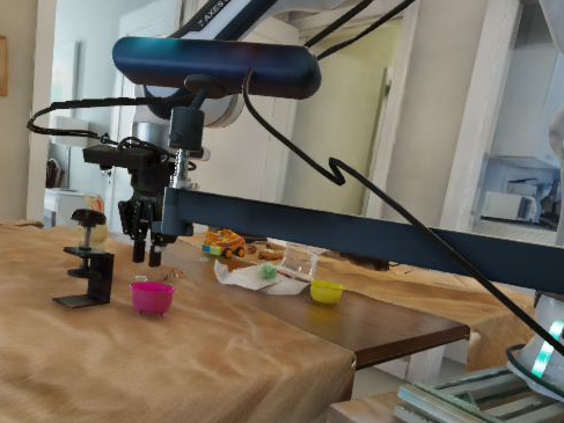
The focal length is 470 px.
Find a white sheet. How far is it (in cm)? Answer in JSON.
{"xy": [242, 279], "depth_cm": 91.1}
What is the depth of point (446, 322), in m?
0.831
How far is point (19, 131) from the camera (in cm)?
240.3
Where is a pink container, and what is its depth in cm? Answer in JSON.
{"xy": [153, 299], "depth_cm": 60.8}
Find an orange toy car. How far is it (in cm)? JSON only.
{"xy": [229, 241], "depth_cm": 124.0}
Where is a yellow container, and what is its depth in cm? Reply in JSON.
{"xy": [329, 291], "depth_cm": 83.2}
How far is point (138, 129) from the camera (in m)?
0.730
